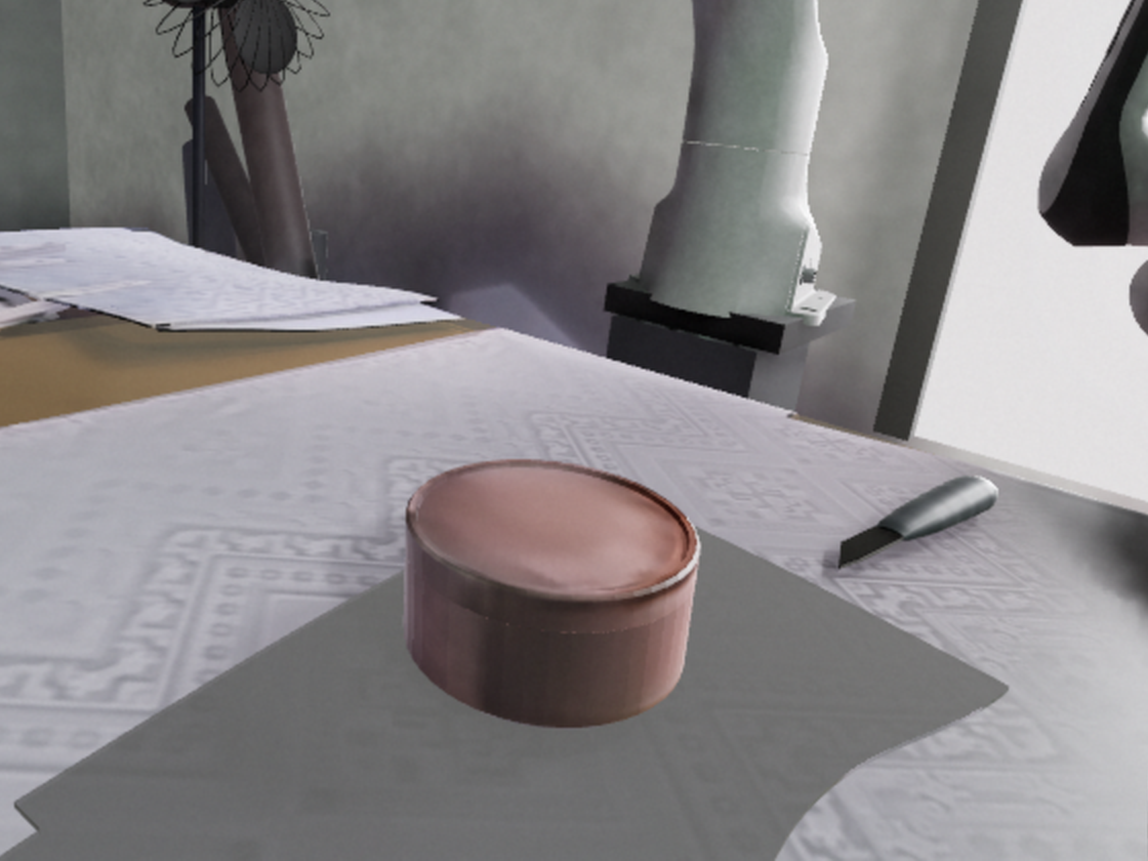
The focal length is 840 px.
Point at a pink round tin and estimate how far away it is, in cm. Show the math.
Location: (587, 677)
Opposite edges: (403, 634), (682, 664)
Size in the image = sqrt((682 - 403)**2 + (664 - 634)**2) = 281 px
True size ~ 8.0 cm
Distance = focal length * true size / size in the image = 840 * 8.0 / 281 = 23.9 cm
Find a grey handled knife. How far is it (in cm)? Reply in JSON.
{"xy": [950, 503], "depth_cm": 37.4}
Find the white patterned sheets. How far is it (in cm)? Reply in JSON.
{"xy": [212, 304], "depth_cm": 60.7}
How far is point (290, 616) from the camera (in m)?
0.27
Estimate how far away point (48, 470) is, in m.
0.35
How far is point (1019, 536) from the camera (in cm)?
38.7
